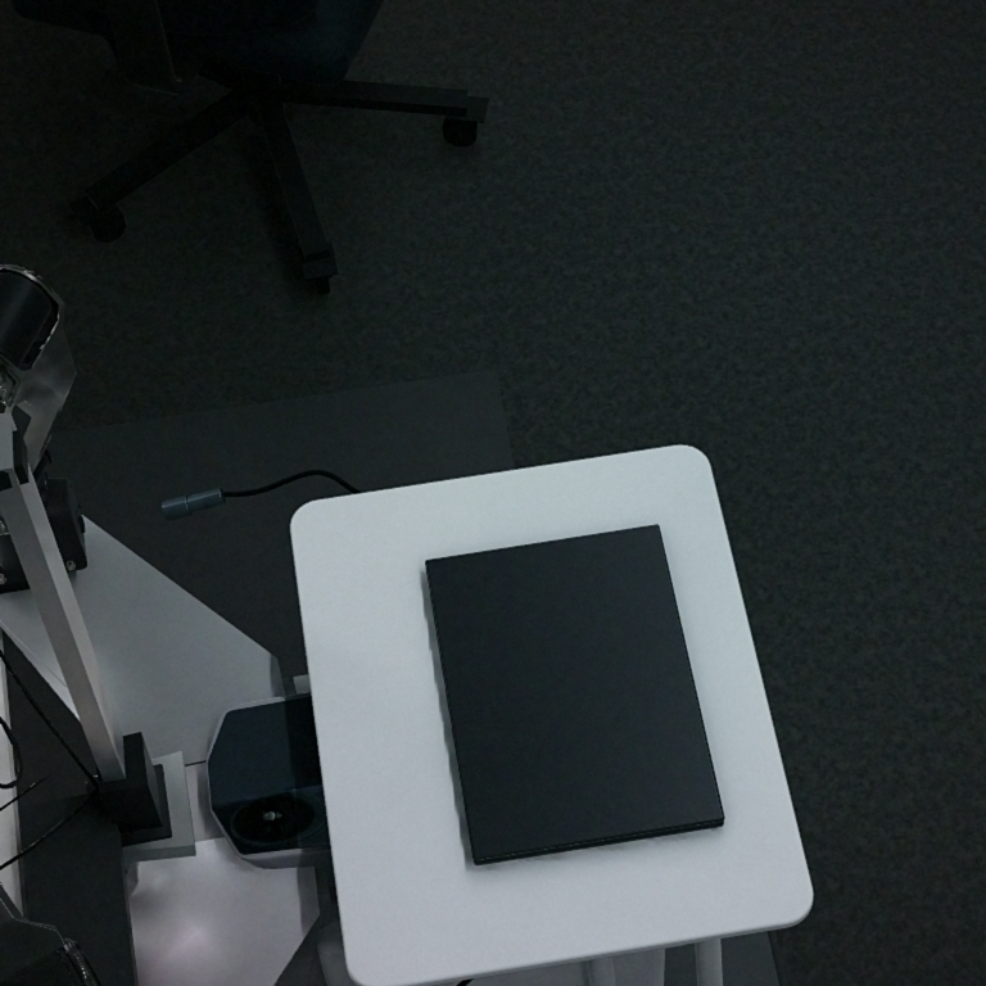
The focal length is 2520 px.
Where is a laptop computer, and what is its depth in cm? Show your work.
Pixel: (571, 720)
Edges: (449, 713), (692, 674)
Size in pixels = √((692 − 449)² + (713 − 674)²) = 246 px
True size ≈ 22.9 cm
Depth = focal length × true size ÷ size in pixels = 2520 × 22.9 ÷ 246 = 234.6 cm
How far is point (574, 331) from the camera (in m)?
3.61
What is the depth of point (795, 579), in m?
3.37
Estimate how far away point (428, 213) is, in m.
3.75
